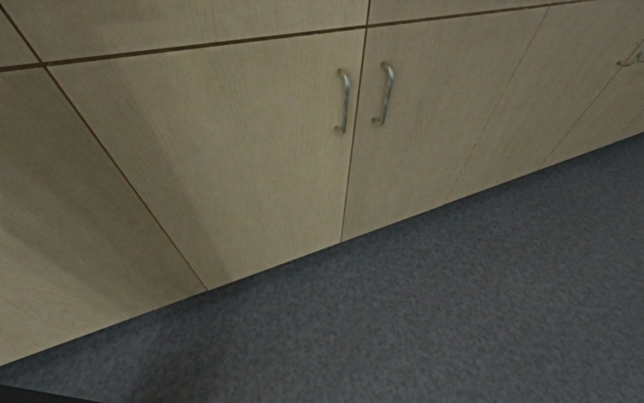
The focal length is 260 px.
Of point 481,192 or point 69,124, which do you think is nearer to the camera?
point 69,124

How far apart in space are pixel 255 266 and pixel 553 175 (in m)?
1.324

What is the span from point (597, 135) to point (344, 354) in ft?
4.025

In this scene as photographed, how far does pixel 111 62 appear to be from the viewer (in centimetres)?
28.8

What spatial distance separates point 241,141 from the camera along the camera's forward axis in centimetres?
41.9

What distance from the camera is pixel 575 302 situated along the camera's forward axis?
31.14 inches

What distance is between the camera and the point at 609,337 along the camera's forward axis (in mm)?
727

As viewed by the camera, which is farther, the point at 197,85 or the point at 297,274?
the point at 297,274

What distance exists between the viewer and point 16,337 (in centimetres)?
52.1

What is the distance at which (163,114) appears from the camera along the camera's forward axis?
34.6 cm

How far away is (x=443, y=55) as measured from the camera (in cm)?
46.0

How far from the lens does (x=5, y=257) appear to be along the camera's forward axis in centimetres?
39.6

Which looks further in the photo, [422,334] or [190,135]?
[422,334]

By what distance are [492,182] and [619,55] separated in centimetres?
42.8

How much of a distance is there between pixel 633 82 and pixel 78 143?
139.6 cm

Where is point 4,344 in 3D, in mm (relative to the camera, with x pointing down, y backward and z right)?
(280, -519, -625)

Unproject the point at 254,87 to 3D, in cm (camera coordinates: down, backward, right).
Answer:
(-15.8, -36.9, -9.4)

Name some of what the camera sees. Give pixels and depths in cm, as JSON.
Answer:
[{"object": "door", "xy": [607, 114], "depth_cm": 90.8}]
